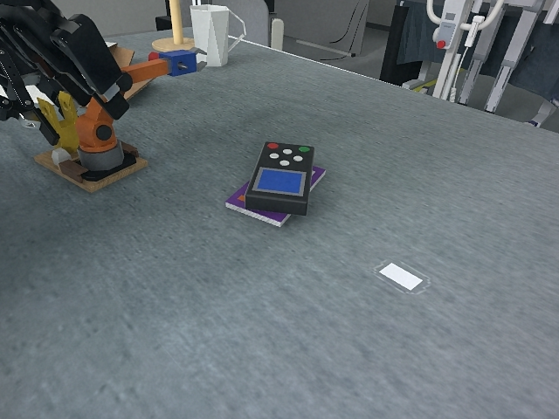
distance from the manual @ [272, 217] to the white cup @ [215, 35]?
508 mm
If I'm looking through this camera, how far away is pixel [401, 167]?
441 mm
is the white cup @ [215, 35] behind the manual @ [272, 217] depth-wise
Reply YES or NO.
YES
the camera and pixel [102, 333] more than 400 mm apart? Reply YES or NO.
NO
